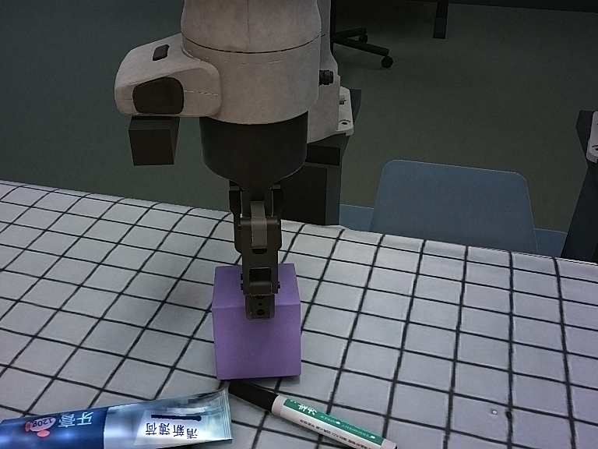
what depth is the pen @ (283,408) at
approximately 48.9 cm
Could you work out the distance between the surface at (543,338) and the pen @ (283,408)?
approximately 25.5 cm
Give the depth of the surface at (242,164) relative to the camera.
approximately 40.8 cm
